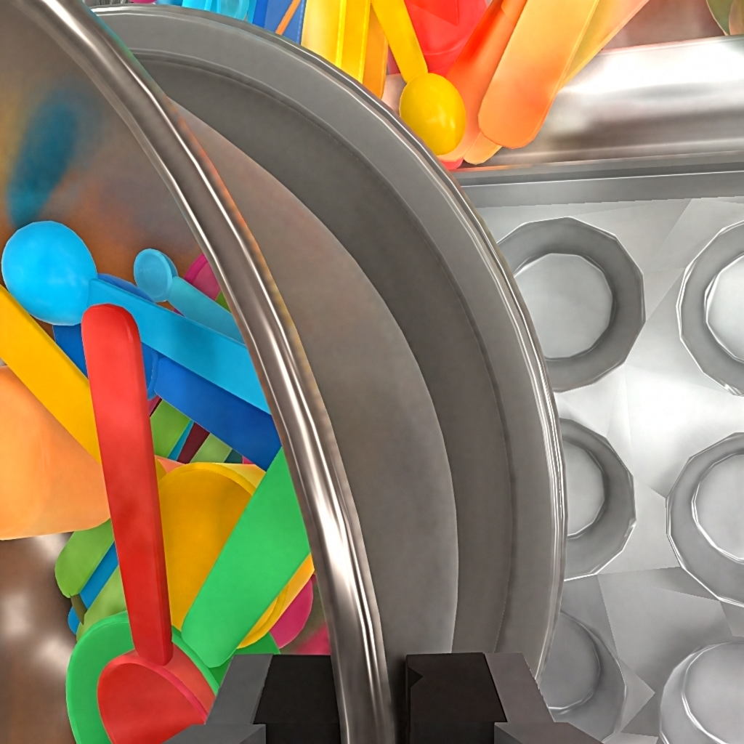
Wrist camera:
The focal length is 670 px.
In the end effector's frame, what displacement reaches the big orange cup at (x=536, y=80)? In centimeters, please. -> 5.2 cm to the right, then 12.5 cm up, then 13.3 cm forward
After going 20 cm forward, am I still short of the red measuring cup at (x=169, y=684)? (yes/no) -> No
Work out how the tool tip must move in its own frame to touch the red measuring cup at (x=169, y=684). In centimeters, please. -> 6.0 cm to the left, then 5.7 cm down, then 10.4 cm forward
